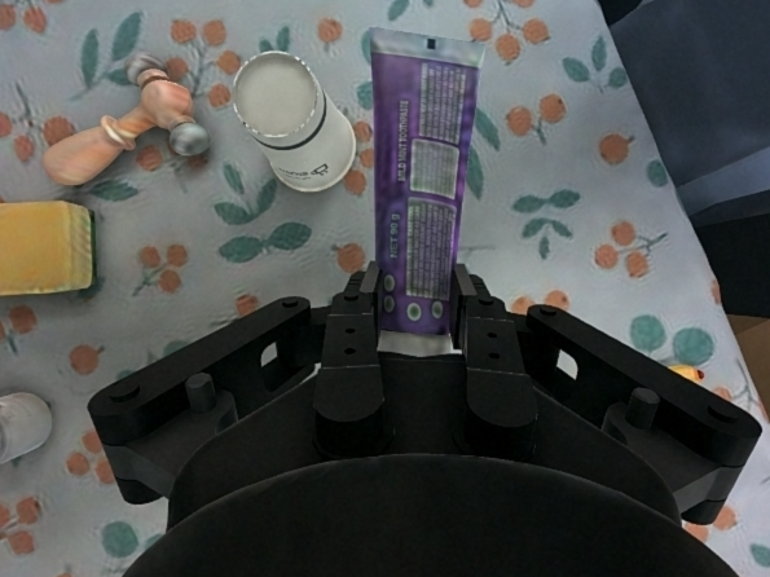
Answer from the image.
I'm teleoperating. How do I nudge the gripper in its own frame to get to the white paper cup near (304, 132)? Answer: left: 6.9 cm, up: 6.2 cm and forward: 10.1 cm
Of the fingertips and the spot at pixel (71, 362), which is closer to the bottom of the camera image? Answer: the spot at pixel (71, 362)
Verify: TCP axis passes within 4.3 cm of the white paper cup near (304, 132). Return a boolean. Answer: false
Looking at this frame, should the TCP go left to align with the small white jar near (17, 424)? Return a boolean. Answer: true
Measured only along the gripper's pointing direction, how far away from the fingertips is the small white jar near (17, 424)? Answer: 6.8 cm
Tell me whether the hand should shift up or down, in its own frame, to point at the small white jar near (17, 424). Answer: down
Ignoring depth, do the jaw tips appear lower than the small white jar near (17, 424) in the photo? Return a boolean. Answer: false
